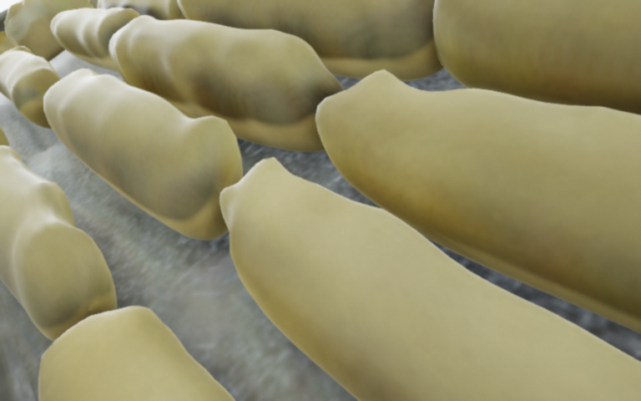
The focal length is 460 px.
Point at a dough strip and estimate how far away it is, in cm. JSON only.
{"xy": [204, 159], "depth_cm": 12.4}
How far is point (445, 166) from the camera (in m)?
0.091
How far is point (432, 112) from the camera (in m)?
0.100
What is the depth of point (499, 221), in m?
0.085
